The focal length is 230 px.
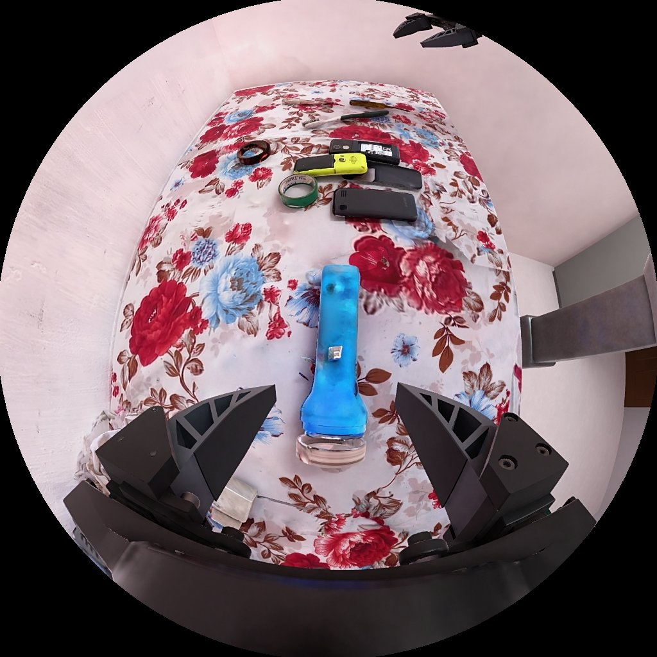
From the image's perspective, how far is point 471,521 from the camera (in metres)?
0.04

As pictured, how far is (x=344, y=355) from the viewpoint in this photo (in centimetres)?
19.0

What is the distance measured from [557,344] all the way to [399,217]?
39.2 centimetres

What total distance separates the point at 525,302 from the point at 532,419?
2.320 feet

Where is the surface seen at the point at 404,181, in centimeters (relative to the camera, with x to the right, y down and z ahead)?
(10.6, -20.5, 26.1)

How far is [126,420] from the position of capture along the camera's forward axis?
0.666 feet

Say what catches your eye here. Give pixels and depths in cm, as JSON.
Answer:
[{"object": "yellow phone", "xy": [301, 166], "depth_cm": 26.2}, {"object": "blue flashlight housing", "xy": [339, 405], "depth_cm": 17.4}, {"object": "black phone back cover", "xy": [367, 197], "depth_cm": 25.3}, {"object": "green tape roll", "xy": [296, 201], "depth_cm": 24.9}]

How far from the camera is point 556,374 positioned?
3.033 feet

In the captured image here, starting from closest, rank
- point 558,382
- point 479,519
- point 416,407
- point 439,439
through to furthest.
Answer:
point 479,519 → point 439,439 → point 416,407 → point 558,382

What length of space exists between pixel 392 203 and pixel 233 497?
1.267 ft

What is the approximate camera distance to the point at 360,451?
6.59 inches

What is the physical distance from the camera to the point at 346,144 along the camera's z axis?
0.28m

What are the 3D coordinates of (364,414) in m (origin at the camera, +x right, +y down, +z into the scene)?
(0.030, 0.072, 0.181)

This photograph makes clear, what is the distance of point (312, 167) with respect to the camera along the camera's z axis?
0.26 metres

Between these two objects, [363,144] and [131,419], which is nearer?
[131,419]

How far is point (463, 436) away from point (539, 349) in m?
0.46

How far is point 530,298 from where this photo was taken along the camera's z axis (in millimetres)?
1020

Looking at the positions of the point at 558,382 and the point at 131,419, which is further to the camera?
the point at 558,382
